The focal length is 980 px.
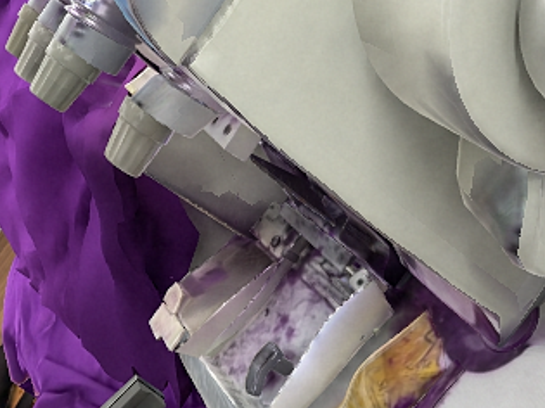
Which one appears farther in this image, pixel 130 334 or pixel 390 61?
pixel 130 334

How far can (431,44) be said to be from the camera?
0.860 feet

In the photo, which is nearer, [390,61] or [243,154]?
[390,61]

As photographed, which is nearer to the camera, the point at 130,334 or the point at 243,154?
the point at 243,154

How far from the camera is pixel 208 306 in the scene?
0.500 meters

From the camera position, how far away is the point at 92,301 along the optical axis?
658mm

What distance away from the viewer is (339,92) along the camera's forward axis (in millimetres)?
309

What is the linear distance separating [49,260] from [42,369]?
2.905 ft

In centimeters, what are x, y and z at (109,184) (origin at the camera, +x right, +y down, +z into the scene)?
(-8.7, -1.1, 52.2)

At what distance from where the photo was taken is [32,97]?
0.734 meters

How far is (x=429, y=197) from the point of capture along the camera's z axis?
0.333 metres

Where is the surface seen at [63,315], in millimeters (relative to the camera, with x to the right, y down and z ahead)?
(-165, 88, 756)

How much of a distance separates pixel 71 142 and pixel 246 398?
0.184 m

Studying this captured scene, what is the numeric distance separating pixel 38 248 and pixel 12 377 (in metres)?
1.095

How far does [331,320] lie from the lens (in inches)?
16.61

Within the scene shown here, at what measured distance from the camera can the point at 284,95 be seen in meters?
0.304

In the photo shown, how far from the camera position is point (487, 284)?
35.4cm

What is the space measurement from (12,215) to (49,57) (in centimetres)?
53.7

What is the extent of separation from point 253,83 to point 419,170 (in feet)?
0.218

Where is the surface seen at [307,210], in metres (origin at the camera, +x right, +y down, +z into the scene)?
(0.017, 0.003, 0.501)

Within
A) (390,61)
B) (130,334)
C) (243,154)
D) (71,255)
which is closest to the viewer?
(390,61)

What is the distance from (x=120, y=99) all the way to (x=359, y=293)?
0.589 ft

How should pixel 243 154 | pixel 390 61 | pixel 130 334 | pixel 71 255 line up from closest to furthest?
pixel 390 61, pixel 243 154, pixel 130 334, pixel 71 255
